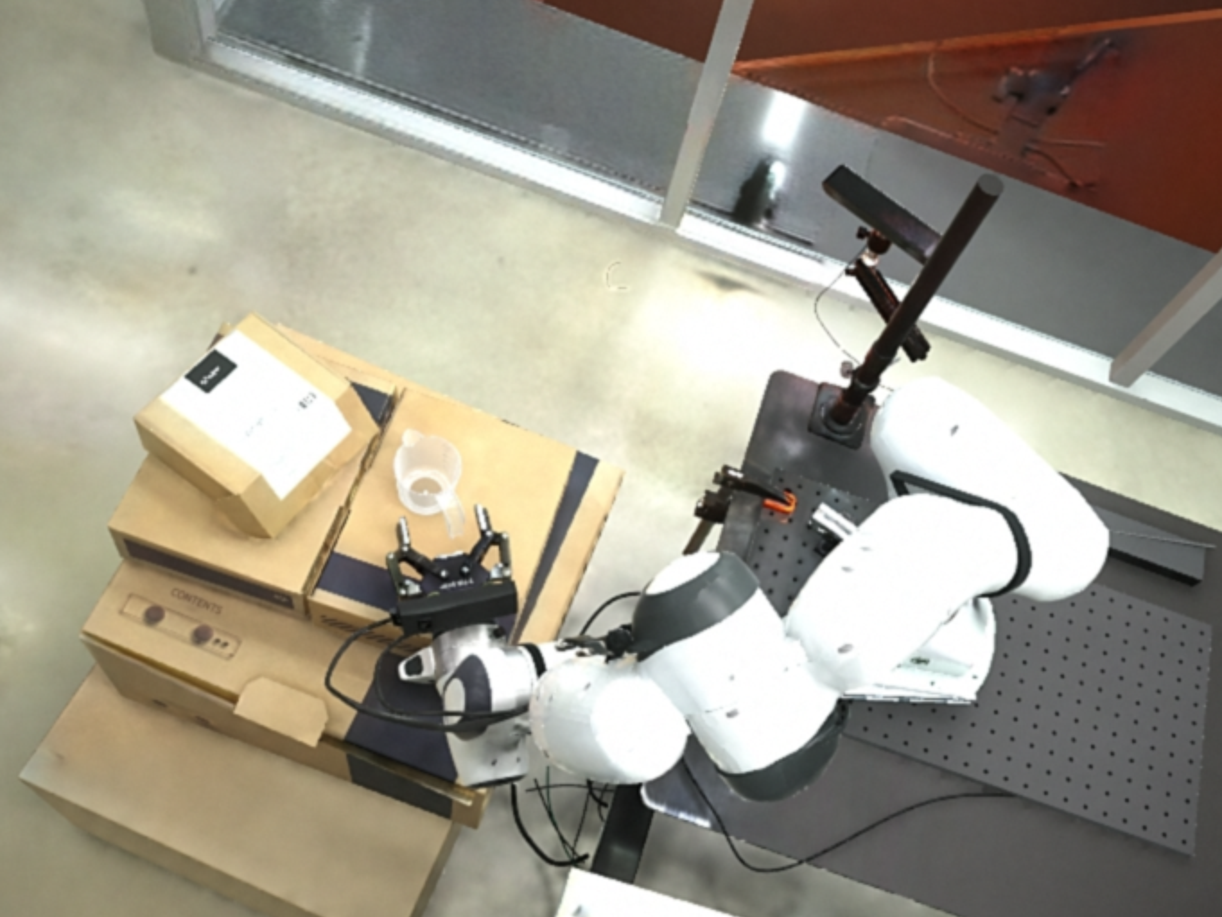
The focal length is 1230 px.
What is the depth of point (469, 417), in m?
1.64
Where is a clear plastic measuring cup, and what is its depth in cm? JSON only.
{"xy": [427, 472], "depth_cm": 159.4}
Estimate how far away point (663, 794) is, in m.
1.38
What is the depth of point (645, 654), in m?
1.00
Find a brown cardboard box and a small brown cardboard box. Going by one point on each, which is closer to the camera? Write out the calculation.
Brown cardboard box: pixel (270, 860), depth ≈ 170.8 cm
Small brown cardboard box: pixel (219, 415), depth ≈ 147.8 cm
Comparison: 147.8 < 170.8
Answer: small brown cardboard box
